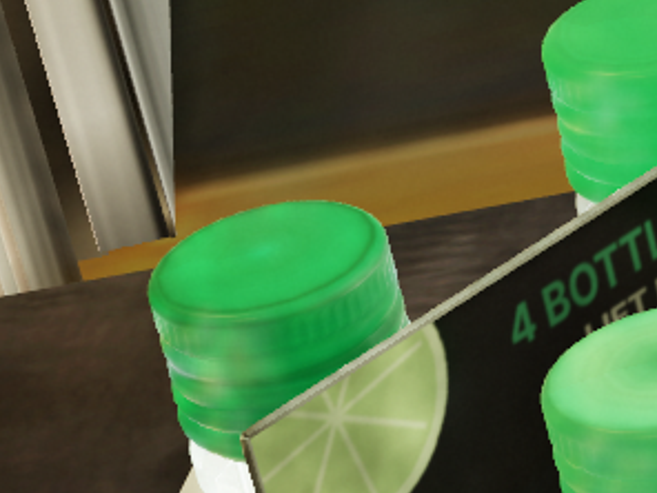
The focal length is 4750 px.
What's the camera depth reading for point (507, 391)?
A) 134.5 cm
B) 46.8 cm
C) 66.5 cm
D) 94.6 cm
B
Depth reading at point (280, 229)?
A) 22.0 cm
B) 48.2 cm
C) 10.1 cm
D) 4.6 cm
B
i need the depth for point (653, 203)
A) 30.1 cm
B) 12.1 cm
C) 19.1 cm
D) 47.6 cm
D
